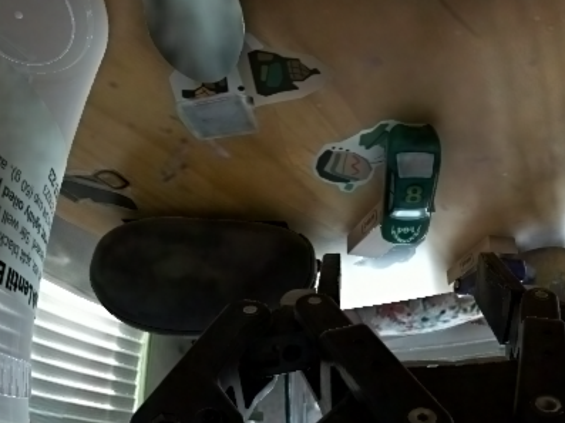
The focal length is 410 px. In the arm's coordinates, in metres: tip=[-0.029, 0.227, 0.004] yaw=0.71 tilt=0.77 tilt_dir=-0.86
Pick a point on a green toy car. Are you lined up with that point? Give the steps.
Green toy car: at (407, 201)
Going straight down, the gripper lands at: (400, 182)
Offset right in the image ~ 0.005 m
Offset up in the image ~ -0.010 m
Image right, in the arm's axes = (cos(yaw), sin(yaw)) = (cos(0.71), sin(0.71)) = (0.758, 0.652)
Image up, in the arm's axes = (-sin(yaw), cos(yaw)) = (-0.652, 0.758)
Move = offset right * image right + offset up * image up = 0.005 * (0.758, 0.652) + (-0.010) * (-0.652, 0.758) = (0.010, -0.004) m
Goal = tip + move = (-0.029, 0.227) + (0.010, -0.004) = (-0.019, 0.223) m
Length of the move = sqrt(0.010**2 + (-0.004)**2) = 0.011 m
Lined up (within 0.02 m)? 0.011 < 0.02, so yes
